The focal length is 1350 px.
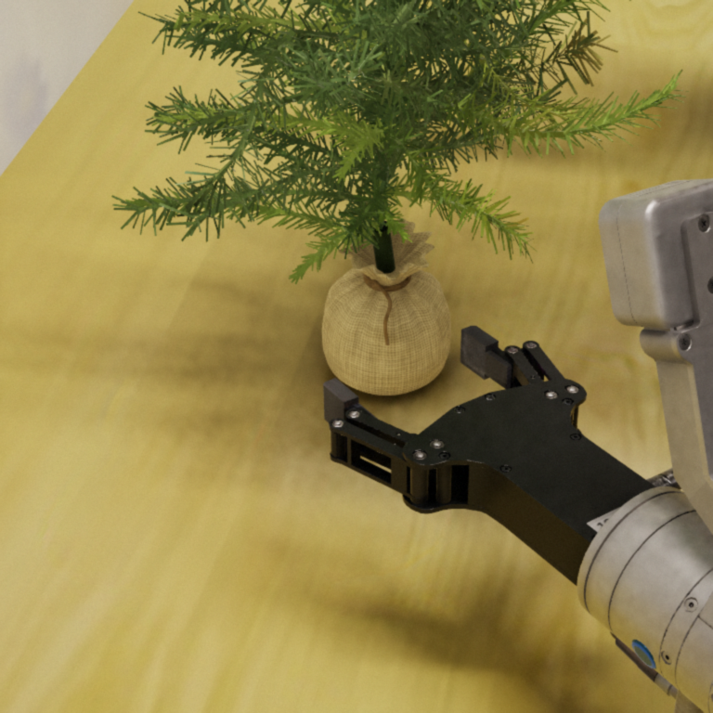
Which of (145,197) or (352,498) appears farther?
(352,498)

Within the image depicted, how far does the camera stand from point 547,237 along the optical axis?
82.4cm

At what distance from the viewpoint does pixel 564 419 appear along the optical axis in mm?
552

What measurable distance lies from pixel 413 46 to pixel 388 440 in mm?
161

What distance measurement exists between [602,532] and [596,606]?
0.03 m

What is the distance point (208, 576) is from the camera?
0.64m

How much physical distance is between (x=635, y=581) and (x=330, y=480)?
245mm

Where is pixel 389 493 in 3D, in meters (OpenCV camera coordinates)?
(0.017, 0.069, 0.679)

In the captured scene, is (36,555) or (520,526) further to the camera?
(36,555)

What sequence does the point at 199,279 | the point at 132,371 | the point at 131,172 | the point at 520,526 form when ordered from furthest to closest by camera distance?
the point at 131,172 > the point at 199,279 > the point at 132,371 > the point at 520,526

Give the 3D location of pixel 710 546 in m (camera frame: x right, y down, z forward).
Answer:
(0.121, 0.065, 0.462)

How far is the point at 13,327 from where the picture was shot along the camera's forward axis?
30.25 inches

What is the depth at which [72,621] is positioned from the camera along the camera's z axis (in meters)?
0.62

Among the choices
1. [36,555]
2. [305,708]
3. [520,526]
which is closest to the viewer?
[520,526]

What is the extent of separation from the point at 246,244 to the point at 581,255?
7.99 inches

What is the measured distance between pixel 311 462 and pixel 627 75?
0.42 meters

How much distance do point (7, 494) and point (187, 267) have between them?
0.625 ft

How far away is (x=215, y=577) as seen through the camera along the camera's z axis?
64.2 cm

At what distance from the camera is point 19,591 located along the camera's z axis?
637 mm

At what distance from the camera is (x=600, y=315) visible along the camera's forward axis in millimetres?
773

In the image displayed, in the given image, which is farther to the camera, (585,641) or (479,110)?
(585,641)

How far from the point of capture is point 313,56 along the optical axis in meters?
0.56

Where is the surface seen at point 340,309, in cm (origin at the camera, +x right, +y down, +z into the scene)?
(-0.9, -2.5, 70.7)
